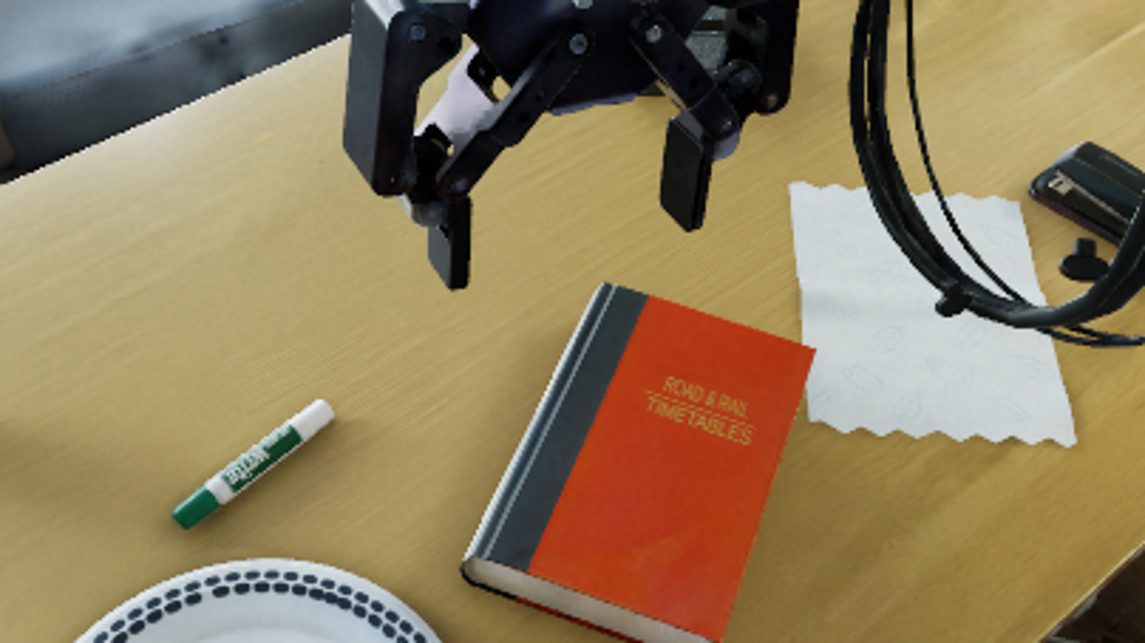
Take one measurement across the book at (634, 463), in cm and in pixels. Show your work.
True size ≈ 16.0 cm
Opposite edges: (530, 426), (764, 511)
Size in pixels = √((764 - 530)² + (511 - 426)²) = 249 px
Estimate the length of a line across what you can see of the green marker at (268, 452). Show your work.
True size ≈ 12.4 cm
Opposite edges: (176, 523), (328, 407)
Size in pixels = √((328 - 176)² + (523 - 407)²) = 191 px
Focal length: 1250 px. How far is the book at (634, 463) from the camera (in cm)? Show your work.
Depth = focal length × true size / size in pixels = 1250 × 16.0 / 249 = 80.3 cm
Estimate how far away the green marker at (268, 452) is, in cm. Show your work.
Depth = focal length × true size / size in pixels = 1250 × 12.4 / 191 = 81.2 cm
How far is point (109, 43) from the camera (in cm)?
154.6
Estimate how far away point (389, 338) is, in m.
0.915
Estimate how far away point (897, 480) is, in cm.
86.8
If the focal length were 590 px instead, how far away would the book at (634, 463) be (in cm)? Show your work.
Depth = focal length × true size / size in pixels = 590 × 16.0 / 249 = 37.9 cm
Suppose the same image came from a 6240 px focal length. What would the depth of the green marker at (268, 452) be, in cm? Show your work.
Depth = focal length × true size / size in pixels = 6240 × 12.4 / 191 = 405.1 cm
